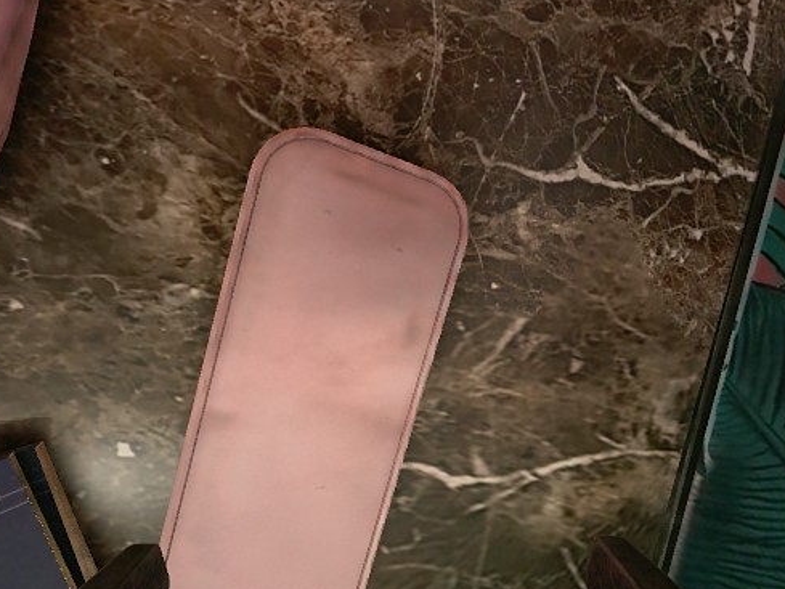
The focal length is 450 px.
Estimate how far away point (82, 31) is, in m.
0.16
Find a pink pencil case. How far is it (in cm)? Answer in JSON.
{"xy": [331, 424], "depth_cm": 18.4}
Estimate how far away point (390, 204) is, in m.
0.17
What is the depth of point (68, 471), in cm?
18.1
